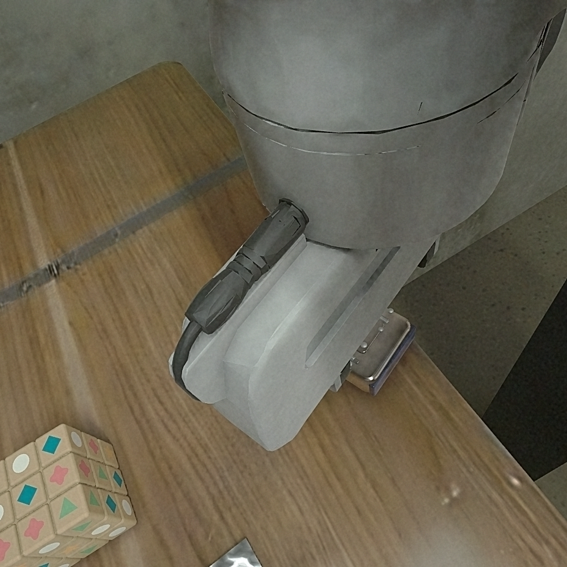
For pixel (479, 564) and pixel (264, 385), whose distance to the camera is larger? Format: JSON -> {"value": "pixel (479, 564)"}
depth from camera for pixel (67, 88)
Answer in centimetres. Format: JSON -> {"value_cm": 52.2}
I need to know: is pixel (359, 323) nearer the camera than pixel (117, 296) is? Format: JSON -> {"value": true}
